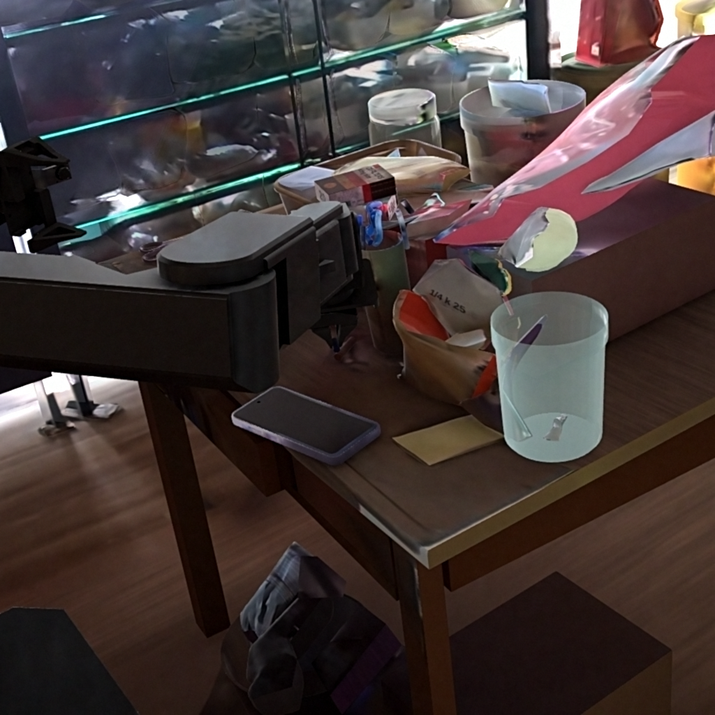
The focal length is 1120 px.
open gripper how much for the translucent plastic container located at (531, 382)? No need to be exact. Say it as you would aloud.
Ten centimetres.

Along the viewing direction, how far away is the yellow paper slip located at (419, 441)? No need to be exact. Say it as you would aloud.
One hundred twenty centimetres.

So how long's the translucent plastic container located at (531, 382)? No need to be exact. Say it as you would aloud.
Eighteen centimetres.

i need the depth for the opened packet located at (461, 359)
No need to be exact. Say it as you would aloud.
One hundred twenty-one centimetres.

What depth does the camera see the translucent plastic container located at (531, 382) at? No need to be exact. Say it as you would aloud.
One hundred ten centimetres.

